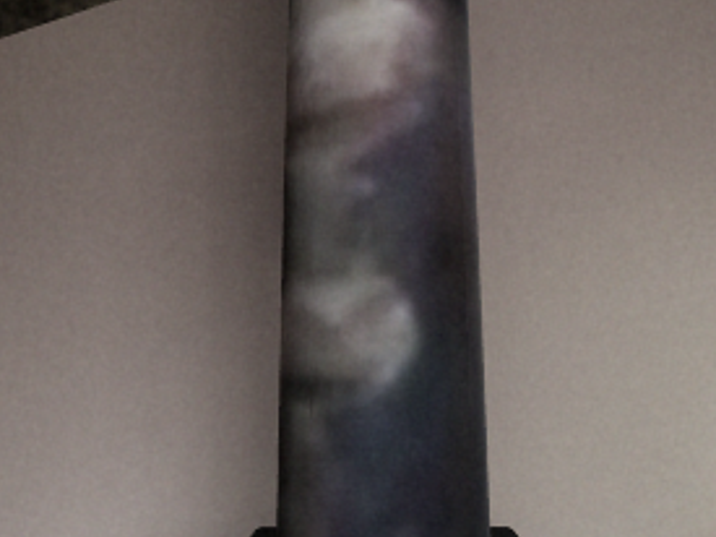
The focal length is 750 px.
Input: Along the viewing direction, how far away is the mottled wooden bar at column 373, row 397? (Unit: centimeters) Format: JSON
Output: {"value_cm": 11.3}
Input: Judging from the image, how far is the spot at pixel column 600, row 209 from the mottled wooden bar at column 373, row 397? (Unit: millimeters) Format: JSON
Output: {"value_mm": 103}
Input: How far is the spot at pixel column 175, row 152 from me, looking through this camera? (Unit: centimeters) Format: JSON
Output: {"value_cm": 19.8}
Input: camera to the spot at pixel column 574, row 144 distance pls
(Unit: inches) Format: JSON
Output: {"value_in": 7.7}
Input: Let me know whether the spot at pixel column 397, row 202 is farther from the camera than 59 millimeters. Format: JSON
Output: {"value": true}
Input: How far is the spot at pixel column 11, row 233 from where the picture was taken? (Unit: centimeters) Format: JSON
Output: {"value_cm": 19.2}
